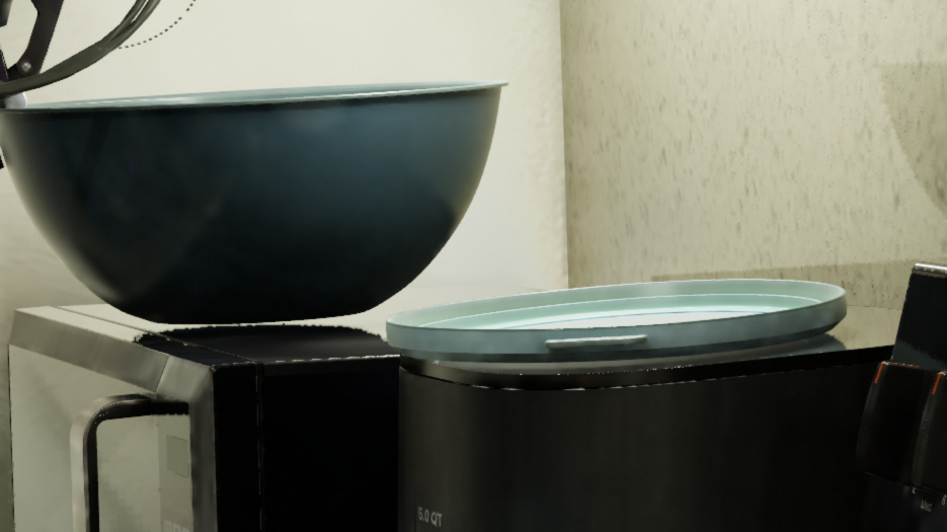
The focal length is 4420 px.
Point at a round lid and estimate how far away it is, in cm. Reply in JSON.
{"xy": [653, 312], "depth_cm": 221.6}
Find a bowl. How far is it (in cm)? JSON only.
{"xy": [124, 210], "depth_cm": 239.4}
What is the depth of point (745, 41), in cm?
250.4
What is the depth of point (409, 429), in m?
2.129
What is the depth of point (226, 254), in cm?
239.6
